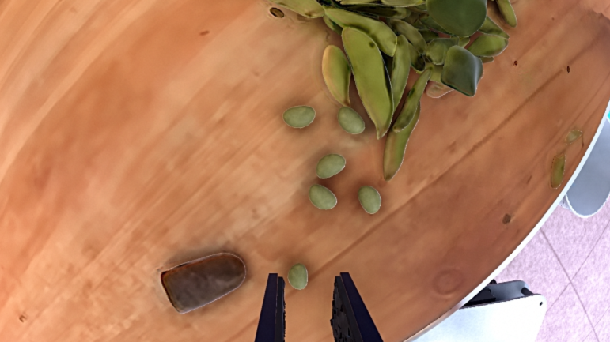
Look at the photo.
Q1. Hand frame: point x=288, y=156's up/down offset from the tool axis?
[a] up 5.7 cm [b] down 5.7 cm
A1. a

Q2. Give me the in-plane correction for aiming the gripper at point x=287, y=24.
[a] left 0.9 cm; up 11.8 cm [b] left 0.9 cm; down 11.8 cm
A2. a

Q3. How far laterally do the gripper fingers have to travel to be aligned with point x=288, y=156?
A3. Left 0.8 cm

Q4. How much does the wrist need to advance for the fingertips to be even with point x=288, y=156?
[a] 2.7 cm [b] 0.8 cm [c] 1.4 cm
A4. a

